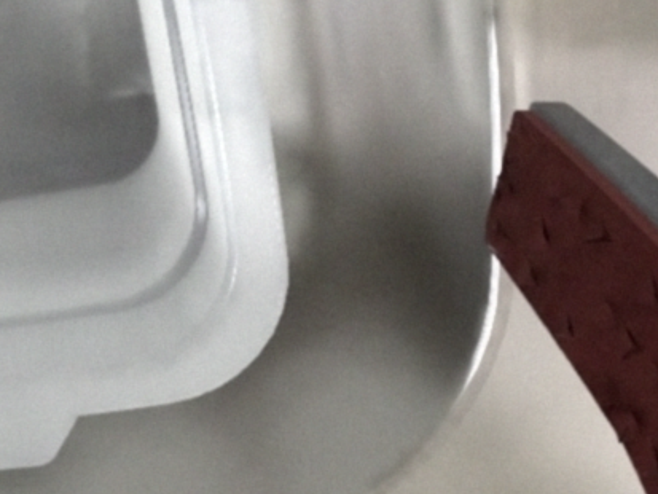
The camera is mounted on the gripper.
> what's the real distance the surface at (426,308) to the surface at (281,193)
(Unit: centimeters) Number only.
9.5
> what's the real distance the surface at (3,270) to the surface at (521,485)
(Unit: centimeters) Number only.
14.3
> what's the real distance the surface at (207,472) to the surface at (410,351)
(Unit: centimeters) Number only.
5.6
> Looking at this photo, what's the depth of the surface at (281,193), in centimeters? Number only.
25.6
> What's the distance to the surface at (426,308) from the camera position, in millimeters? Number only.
175
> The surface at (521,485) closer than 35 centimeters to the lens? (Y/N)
Y
